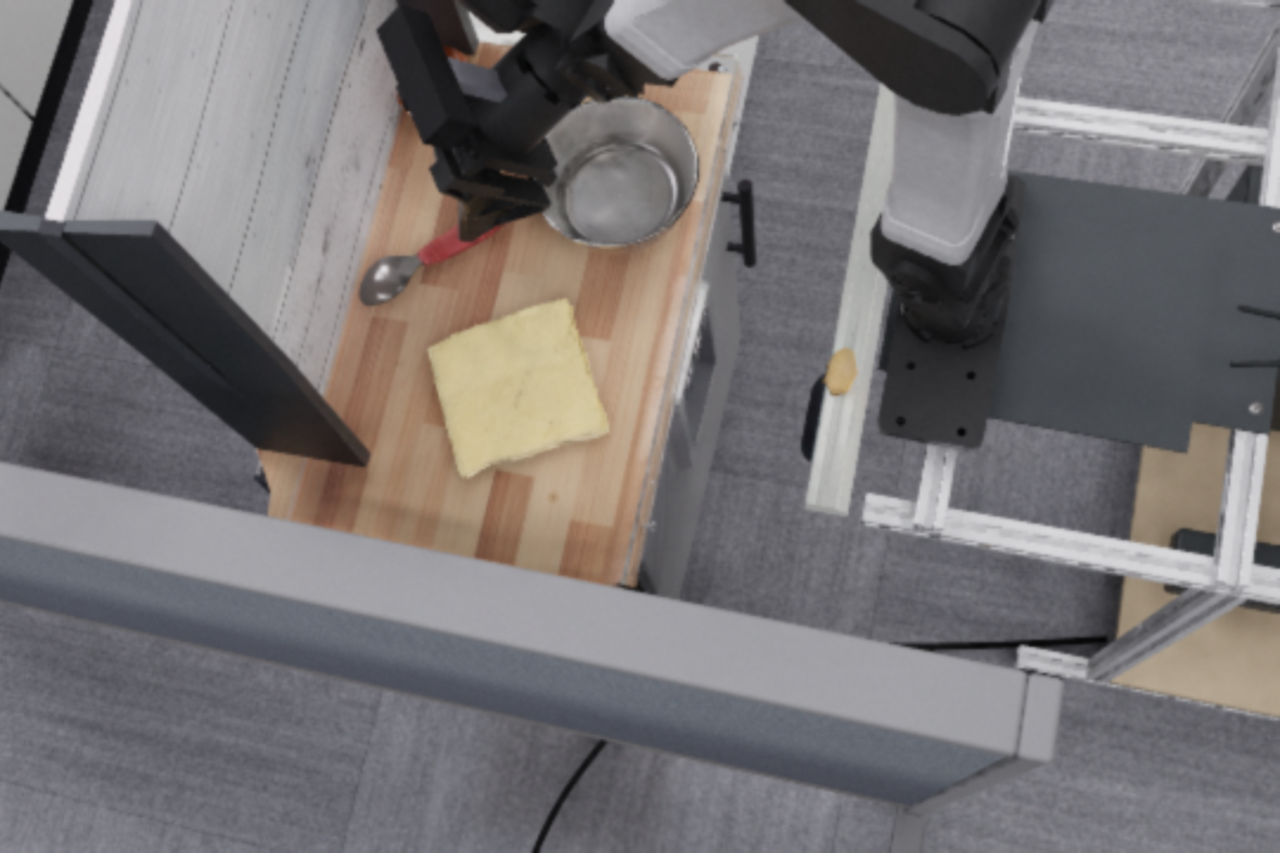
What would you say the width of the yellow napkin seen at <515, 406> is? 10.9 cm.
